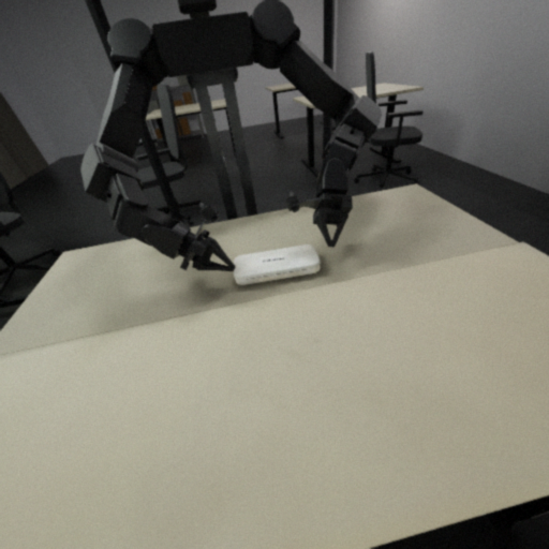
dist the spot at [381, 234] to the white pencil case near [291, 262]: 0.276 meters
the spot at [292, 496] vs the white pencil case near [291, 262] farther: the white pencil case near [291, 262]
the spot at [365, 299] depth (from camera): 0.528 meters
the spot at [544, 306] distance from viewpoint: 0.467 meters
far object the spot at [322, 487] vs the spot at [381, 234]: the spot at [381, 234]
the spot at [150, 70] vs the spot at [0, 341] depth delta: 0.200 meters
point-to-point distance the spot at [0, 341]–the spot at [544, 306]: 1.072 meters
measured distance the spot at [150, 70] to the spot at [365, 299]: 0.869 meters
